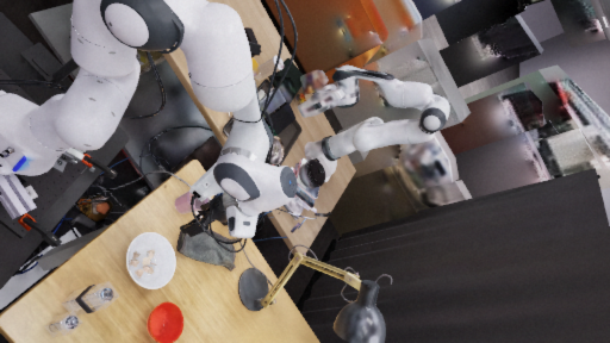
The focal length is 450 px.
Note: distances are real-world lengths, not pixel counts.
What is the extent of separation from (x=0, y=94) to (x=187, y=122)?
1510 millimetres

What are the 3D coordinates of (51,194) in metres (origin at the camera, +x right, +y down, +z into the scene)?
(-0.665, 0.061, 1.194)

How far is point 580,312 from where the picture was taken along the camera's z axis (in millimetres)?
1832

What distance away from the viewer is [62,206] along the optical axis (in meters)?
1.222

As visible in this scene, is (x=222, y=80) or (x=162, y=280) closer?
(x=222, y=80)

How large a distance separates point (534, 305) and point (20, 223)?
1964 mm

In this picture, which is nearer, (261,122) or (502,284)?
(261,122)

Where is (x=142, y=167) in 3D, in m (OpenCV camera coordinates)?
(-0.812, -0.021, 2.271)

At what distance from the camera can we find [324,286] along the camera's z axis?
3.024 meters

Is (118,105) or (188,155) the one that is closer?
(118,105)

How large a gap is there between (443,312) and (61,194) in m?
1.800

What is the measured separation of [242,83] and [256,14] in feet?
5.431

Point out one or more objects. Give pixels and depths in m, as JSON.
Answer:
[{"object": "small clear container", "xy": [63, 329], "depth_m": 1.006}, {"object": "white bowl", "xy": [155, 239], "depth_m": 1.304}, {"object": "desk lamp", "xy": [363, 311], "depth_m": 1.269}, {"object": "red bowl", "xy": [160, 322], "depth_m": 1.274}, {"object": "tall clear container", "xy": [94, 299], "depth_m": 1.011}]

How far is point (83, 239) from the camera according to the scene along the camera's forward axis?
1.593 m

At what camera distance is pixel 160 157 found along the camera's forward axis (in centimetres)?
234.8

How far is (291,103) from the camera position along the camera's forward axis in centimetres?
230.2

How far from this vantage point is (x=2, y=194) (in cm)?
107.0

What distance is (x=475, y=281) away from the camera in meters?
2.315
